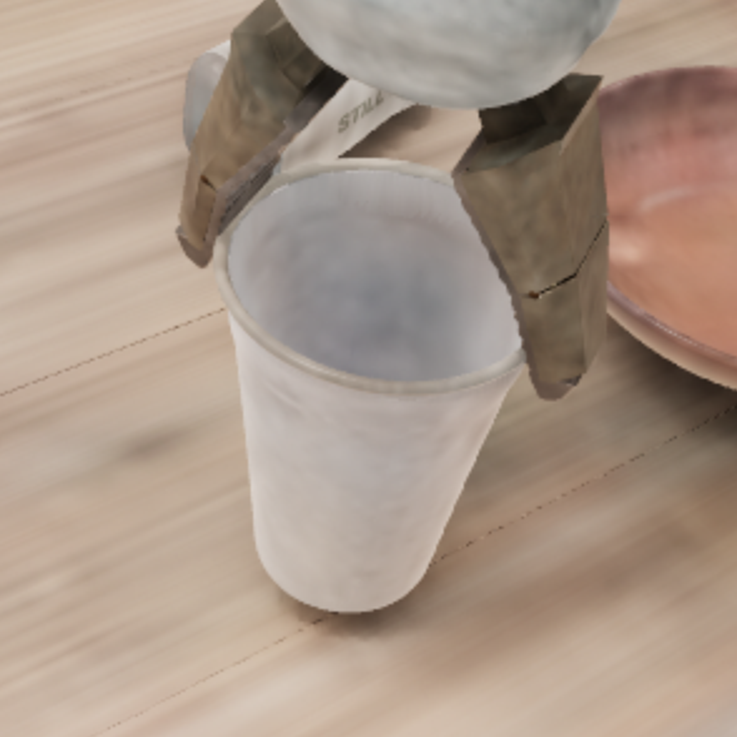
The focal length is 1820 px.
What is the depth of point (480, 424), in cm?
55.5
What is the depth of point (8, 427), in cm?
67.0
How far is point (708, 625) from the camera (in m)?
0.648
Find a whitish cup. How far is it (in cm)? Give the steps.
Position in the image: (387, 339)
Edge pixels: (345, 158), (412, 588)
Apparent size = √((412 - 345)² + (588 - 158)²) = 435 px
Real size ≈ 14.6 cm
Distance from the camera = focal length × real size / apparent size = 1820 × 14.6 / 435 = 61.1 cm
